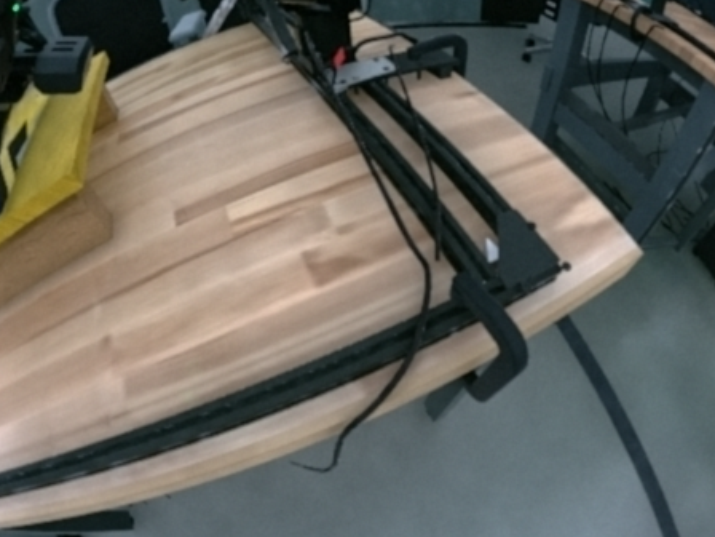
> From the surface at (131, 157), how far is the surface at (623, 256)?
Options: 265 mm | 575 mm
575 mm
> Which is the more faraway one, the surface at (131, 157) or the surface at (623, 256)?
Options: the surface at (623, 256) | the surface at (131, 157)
the surface at (131, 157)
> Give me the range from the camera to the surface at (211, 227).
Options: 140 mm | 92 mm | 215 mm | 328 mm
328 mm
